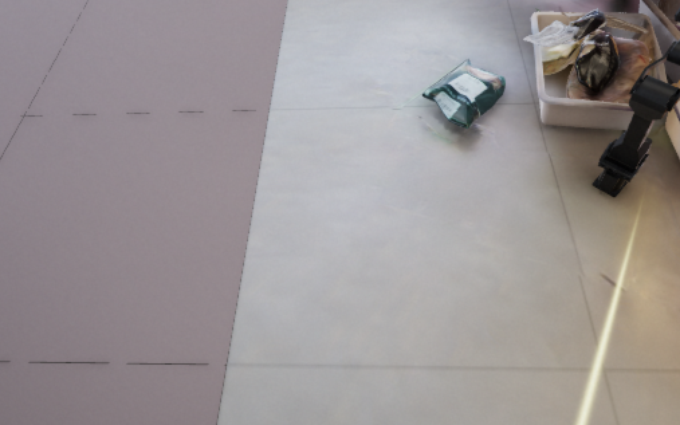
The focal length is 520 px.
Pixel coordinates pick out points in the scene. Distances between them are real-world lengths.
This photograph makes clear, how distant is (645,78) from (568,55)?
0.51m

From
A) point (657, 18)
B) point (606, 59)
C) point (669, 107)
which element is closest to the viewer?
point (669, 107)

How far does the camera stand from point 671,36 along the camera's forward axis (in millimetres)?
1486

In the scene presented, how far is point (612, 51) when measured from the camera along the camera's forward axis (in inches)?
55.67

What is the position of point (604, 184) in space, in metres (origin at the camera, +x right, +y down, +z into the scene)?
(0.673, -0.072, 1.311)

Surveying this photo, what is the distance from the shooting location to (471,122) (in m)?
1.45

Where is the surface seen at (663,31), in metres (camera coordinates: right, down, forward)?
(0.953, -0.534, 1.518)

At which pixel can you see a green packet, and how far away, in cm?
(460, 85), 152.3 cm

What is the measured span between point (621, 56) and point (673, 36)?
7.01 inches

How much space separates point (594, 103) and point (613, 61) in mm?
169

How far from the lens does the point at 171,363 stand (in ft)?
3.76

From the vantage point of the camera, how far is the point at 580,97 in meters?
1.41

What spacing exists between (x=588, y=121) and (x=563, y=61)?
208 mm

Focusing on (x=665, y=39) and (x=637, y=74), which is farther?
(x=665, y=39)

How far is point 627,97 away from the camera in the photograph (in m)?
1.38

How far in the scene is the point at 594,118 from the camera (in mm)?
1407

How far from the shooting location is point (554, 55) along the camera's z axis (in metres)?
1.49

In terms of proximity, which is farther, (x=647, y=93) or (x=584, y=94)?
(x=584, y=94)
